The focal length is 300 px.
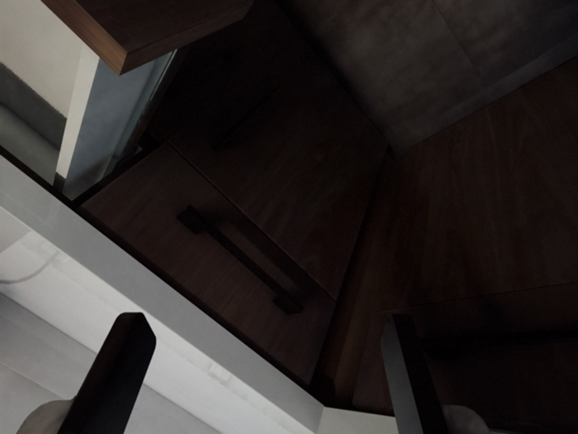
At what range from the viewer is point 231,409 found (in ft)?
1.766

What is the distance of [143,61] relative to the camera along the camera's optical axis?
188 mm

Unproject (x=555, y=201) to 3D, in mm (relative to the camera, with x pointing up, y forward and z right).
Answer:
(22, 420, 372)

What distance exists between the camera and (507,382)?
31.0 centimetres

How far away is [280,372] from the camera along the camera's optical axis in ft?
1.348

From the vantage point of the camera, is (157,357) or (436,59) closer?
(157,357)

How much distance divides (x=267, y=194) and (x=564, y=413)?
0.435 m

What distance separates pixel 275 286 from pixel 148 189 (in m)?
0.213

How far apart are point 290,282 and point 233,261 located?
0.106 metres

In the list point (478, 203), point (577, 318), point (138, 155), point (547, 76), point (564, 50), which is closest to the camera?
point (577, 318)

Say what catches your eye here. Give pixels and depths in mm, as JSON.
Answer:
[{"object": "cabinet door", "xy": [297, 164], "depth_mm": 600}]

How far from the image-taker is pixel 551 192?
433mm

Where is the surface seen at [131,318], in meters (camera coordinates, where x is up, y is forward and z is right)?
(-0.033, 0.099, -0.052)

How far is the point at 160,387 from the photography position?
727 millimetres

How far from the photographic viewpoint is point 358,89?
3.036ft

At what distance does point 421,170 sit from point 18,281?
2.789 ft

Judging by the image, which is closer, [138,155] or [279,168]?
[138,155]

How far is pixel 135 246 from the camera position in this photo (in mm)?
355
